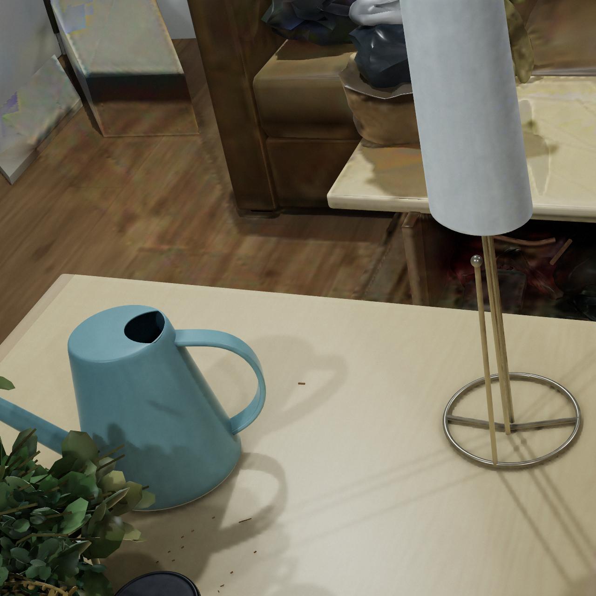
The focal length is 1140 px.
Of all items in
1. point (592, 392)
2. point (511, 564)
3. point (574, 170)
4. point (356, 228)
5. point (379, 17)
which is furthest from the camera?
point (356, 228)

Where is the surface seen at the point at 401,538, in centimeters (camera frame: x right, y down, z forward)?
(9.2, 21.6, 102.4)

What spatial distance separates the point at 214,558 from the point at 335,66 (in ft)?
5.751

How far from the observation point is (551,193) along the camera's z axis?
204.2 cm

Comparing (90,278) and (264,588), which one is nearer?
(264,588)

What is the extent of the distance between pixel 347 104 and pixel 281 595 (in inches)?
69.40

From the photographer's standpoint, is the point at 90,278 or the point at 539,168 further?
the point at 539,168

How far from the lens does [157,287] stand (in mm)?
1416

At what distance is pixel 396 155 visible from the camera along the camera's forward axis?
224.7 centimetres

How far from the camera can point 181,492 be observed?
109.3cm

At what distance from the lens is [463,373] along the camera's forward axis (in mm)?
1188

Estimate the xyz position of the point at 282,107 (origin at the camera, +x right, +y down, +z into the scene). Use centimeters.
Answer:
(-3.7, -44.5, 267.7)

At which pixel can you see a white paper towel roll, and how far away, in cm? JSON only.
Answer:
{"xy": [466, 71], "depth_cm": 83.8}

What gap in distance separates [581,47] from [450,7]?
1.777m

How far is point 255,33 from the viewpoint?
270.7cm

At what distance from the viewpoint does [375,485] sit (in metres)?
1.081

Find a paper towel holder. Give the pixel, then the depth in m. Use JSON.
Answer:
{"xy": [504, 376], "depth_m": 1.077}

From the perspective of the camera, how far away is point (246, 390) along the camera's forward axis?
1.226 m

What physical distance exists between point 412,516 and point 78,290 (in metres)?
0.590
